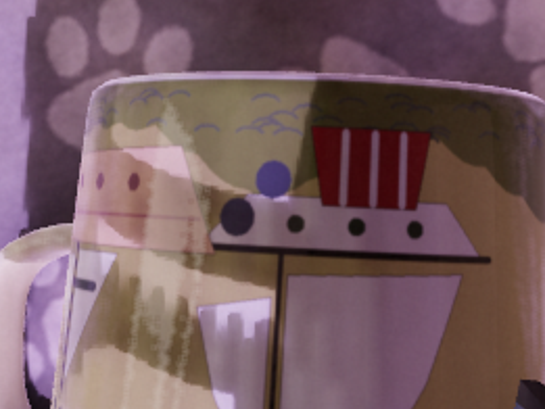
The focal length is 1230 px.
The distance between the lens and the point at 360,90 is 173 millimeters.
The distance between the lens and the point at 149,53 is 248 millimeters.
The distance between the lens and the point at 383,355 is 171 millimeters.
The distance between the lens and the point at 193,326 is 173 millimeters.
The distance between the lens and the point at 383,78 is 175 millimeters.
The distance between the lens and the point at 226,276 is 172 millimeters.
